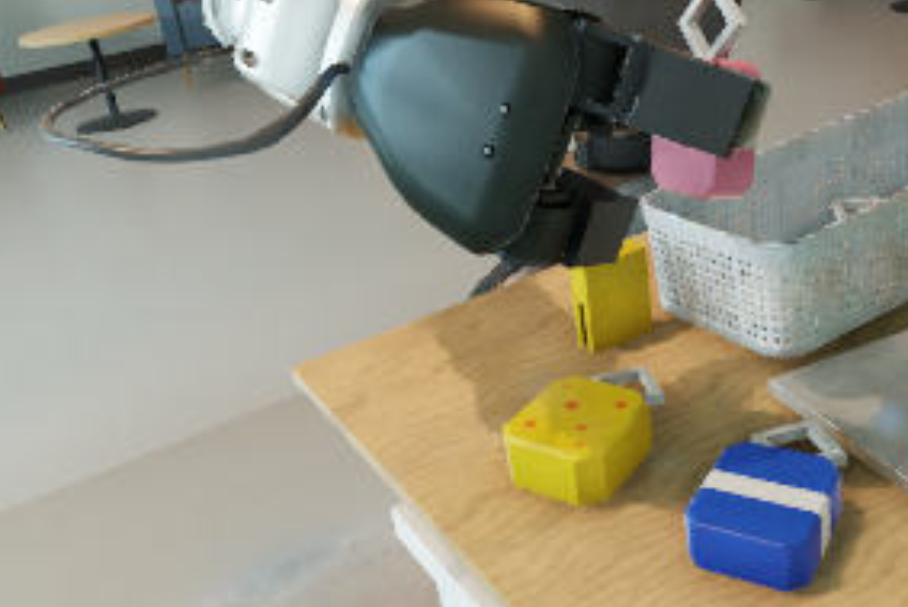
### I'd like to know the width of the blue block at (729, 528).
~4.6 cm

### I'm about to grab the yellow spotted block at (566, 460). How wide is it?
~5.9 cm

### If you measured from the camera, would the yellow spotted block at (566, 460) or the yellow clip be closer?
The yellow spotted block

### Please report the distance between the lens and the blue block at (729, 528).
~32.3 cm

